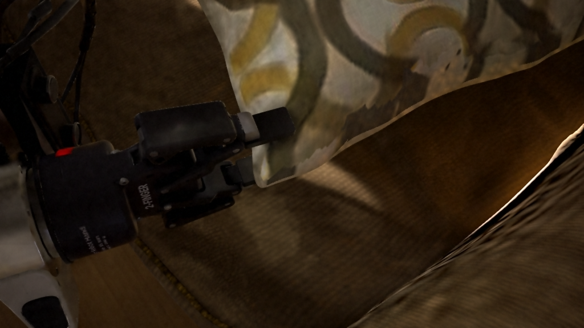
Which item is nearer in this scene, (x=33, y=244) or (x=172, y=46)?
(x=33, y=244)

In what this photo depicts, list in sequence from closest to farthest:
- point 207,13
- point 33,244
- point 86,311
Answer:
point 33,244 < point 207,13 < point 86,311

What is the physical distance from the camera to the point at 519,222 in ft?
1.457

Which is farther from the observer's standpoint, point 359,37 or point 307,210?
point 307,210

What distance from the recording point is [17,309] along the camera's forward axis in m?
0.363

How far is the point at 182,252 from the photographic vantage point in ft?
1.764

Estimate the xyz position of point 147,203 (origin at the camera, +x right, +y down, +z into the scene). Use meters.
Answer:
(-0.104, 0.028, 0.406)

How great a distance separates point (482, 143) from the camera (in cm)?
61.4

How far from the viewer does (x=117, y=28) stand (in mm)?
649

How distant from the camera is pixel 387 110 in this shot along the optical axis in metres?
0.441

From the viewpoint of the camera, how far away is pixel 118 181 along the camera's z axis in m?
0.363

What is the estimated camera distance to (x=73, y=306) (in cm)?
39.9

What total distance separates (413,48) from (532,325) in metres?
0.219

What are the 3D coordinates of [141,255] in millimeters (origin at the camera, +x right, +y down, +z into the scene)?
(-147, 90, 550)

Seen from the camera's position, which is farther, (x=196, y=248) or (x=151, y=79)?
(x=151, y=79)

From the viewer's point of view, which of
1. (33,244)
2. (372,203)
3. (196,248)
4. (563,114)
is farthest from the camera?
(563,114)

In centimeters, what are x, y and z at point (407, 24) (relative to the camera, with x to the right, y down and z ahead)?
(8.9, -10.7, 43.5)

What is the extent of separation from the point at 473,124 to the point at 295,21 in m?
0.293

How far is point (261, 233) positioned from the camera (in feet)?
1.832

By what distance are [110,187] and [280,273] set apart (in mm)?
229

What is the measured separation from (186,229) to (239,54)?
19.6 cm

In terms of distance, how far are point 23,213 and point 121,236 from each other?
0.063m

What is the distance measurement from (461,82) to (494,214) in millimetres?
168
